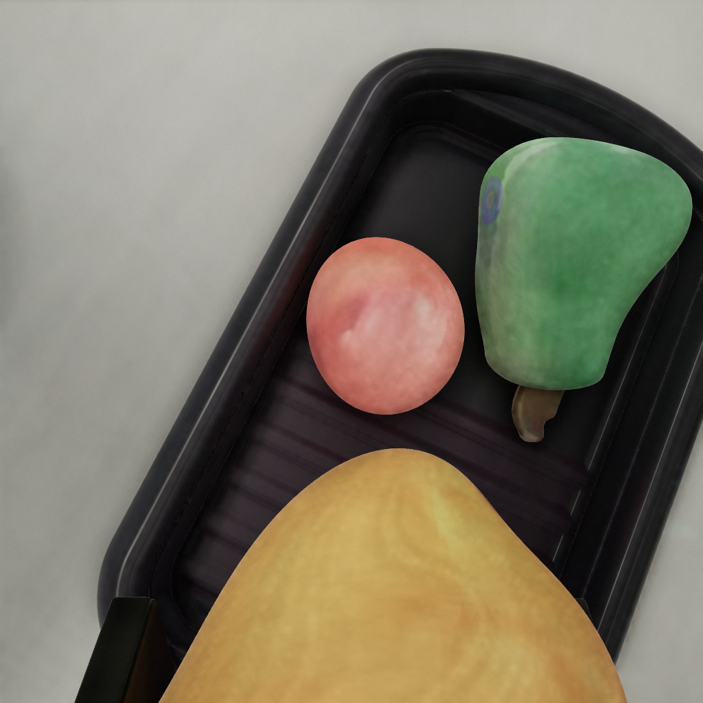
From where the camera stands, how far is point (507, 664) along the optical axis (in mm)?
65

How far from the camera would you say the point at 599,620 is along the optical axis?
18.4 cm

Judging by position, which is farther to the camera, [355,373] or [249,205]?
[249,205]

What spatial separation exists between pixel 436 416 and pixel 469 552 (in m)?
0.14

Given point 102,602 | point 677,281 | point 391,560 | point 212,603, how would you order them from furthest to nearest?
point 677,281
point 212,603
point 102,602
point 391,560

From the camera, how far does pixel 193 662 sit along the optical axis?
0.08 metres

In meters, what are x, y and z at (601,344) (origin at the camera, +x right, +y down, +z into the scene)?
(0.078, -0.002, 0.193)

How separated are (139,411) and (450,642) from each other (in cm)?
17.8

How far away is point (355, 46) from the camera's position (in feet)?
0.83

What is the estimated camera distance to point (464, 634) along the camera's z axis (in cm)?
6.8

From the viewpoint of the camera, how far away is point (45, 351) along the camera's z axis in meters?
0.23

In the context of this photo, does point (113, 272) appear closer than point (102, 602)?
No

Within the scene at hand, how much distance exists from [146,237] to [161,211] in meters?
0.01

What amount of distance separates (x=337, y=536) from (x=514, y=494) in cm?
14.7

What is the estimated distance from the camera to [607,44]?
25.9cm

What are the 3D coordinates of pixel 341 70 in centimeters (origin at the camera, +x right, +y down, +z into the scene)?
(-0.4, -11.5, 25.2)

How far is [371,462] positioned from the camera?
0.10 meters
